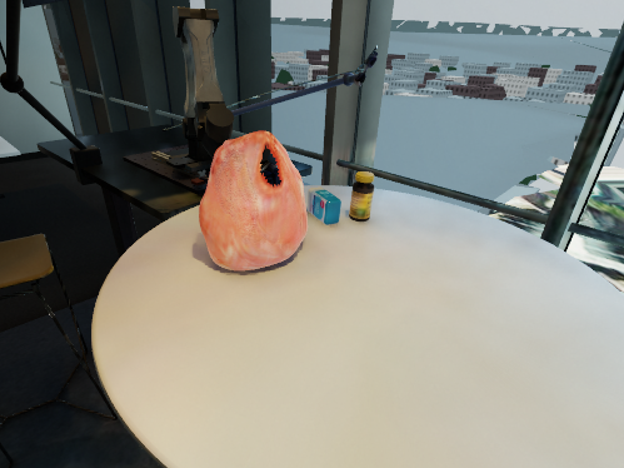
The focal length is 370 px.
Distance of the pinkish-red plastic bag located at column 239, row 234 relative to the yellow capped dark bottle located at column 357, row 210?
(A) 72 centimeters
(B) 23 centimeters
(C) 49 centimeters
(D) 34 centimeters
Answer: D
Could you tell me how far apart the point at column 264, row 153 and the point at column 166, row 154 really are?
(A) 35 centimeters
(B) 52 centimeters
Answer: B
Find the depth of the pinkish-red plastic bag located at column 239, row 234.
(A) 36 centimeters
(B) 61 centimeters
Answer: B
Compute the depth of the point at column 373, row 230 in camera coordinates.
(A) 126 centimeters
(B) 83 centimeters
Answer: B
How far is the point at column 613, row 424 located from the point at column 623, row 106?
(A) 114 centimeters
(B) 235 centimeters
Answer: A
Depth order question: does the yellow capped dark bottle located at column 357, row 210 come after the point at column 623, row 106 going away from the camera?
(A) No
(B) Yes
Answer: A
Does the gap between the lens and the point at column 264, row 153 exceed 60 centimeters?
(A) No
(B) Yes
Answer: B
